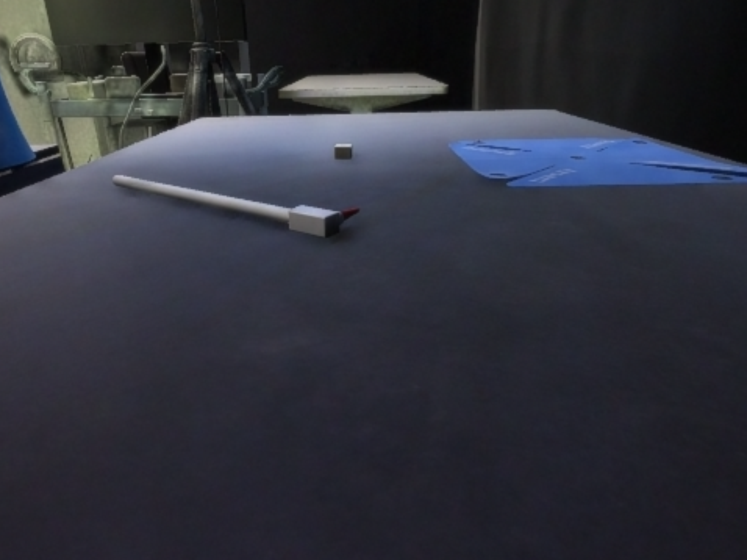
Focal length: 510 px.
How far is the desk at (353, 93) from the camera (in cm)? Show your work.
True size ≈ 59.2 cm
Edge pixels: (278, 93), (448, 93)
Size in pixels = 448 − 278 = 170 px
Distance from the camera = focal length × true size / size in pixels = 510 × 59.2 / 170 = 177.6 cm
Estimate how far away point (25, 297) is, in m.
0.223
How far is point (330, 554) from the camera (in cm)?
10.4
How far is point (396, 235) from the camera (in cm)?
28.7
